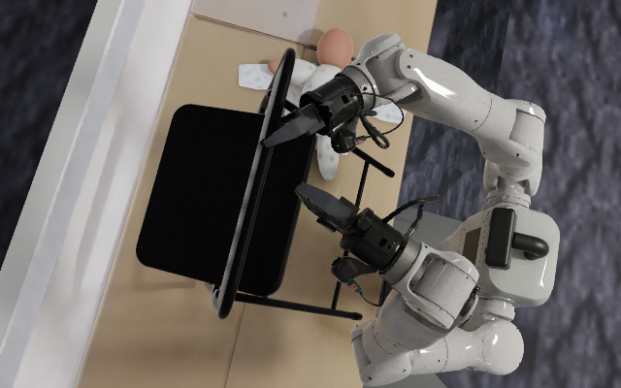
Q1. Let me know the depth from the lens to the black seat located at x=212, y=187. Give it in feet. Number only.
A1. 4.3

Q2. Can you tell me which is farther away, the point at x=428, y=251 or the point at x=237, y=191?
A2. point at x=237, y=191

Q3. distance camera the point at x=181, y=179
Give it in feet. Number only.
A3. 4.3

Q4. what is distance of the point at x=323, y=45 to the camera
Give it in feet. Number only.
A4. 6.3

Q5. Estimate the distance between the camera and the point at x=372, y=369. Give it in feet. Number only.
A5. 3.6

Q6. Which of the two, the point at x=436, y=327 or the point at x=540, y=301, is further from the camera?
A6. point at x=540, y=301

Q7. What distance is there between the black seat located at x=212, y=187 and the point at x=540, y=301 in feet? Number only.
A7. 2.4

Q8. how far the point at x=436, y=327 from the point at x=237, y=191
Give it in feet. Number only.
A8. 1.7

